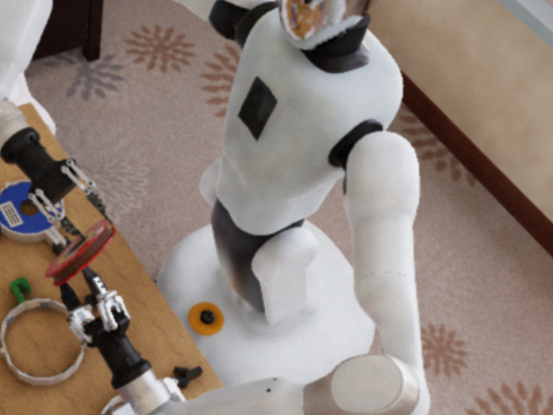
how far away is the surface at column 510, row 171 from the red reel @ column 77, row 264 79.7 in
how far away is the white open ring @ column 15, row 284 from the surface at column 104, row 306 12.9 in
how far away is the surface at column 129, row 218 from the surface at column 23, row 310 39.9 in
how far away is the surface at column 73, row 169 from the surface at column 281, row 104 13.1 in
